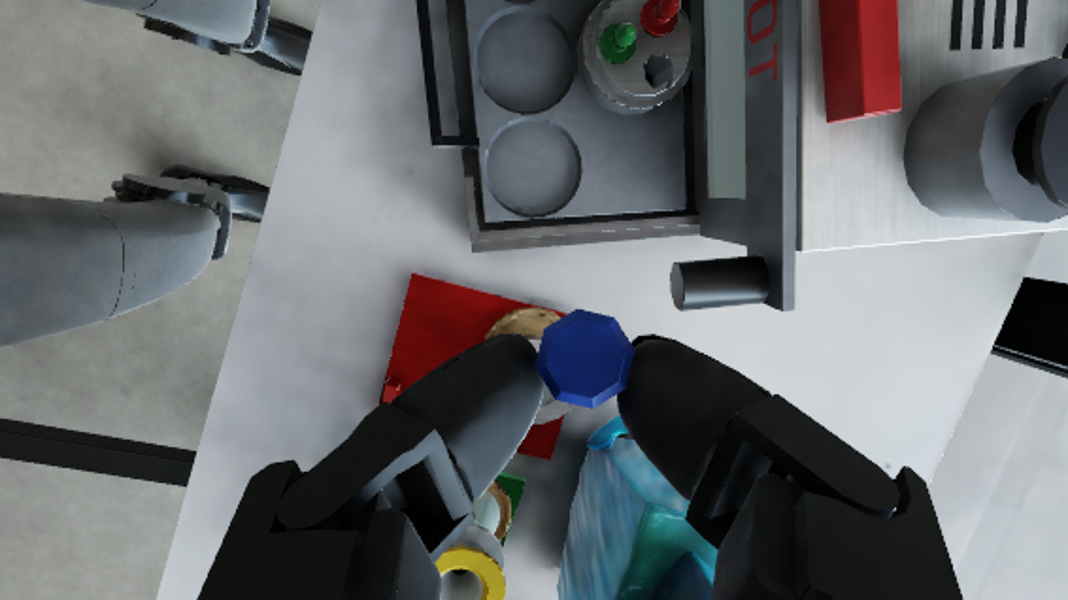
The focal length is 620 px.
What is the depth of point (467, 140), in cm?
25.8
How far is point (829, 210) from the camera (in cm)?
20.8
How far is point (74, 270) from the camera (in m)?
0.424
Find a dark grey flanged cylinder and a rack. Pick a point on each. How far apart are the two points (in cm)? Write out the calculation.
Dark grey flanged cylinder: at (987, 153), depth ≈ 17.6 cm
Rack: at (557, 95), depth ≈ 26.9 cm
Offset across the image ≈ 13.8 cm
Depth offset = 26.9 − 17.6 = 9.3 cm
Distance = √(offset across the image² + depth offset²) = √(13.8² + 9.3²) = 16.6 cm
